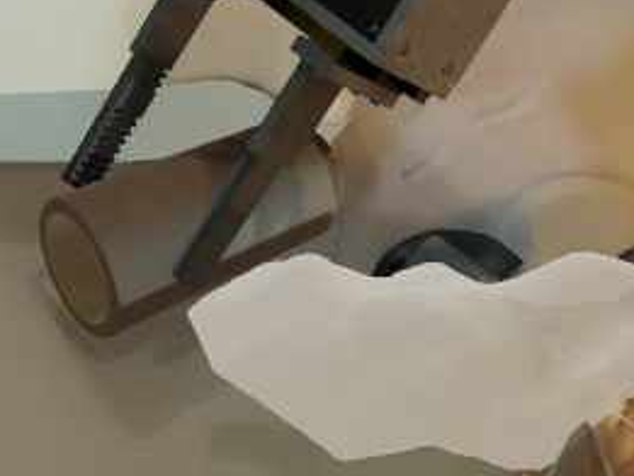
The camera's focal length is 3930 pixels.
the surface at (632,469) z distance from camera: 1.41 m.
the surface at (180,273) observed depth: 1.44 m.
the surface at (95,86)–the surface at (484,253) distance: 0.16 m.
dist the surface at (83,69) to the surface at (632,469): 0.27 m.
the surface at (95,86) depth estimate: 1.51 m.
